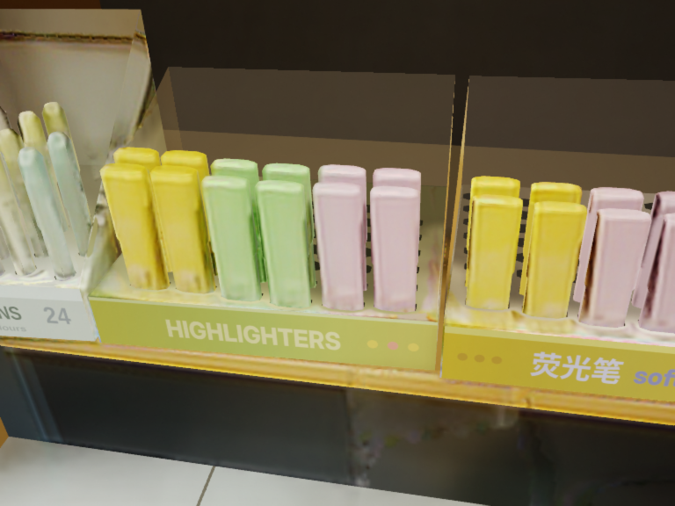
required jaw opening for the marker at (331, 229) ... 2.2 cm.
